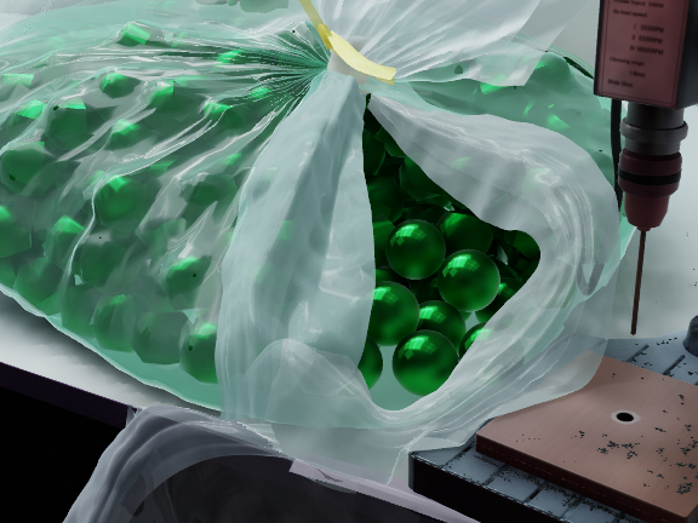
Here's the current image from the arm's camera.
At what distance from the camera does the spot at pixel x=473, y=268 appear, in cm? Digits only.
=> 65.3
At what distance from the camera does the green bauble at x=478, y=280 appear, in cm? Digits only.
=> 65.1
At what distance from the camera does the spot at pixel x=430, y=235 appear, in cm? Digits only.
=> 68.5
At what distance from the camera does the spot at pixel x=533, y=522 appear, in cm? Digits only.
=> 49.8
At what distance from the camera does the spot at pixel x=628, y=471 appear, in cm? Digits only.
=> 50.0
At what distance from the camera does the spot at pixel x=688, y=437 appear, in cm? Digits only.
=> 52.6
